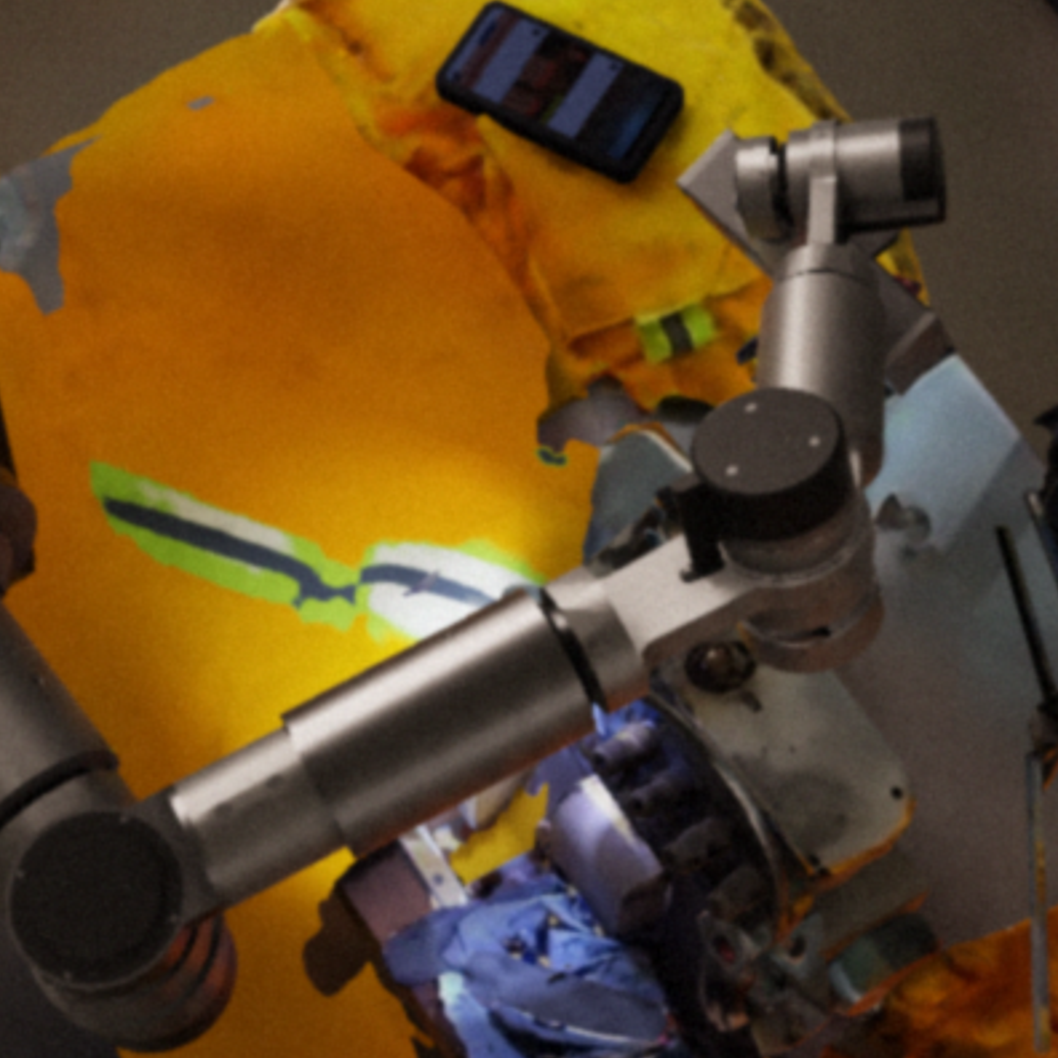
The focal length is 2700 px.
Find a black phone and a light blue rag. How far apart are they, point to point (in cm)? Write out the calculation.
Black phone: at (559, 68), depth ≈ 180.5 cm
Light blue rag: at (508, 941), depth ≈ 158.4 cm
Gap in the image plane ≈ 54.2 cm
Depth gap = 180.5 - 158.4 = 22.1 cm
Distance = √(gap in the image plane² + depth gap²) = √(54.2² + 22.1²) = 58.5 cm
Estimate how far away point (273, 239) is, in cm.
178.0
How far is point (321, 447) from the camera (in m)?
1.685
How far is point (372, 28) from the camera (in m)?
1.858
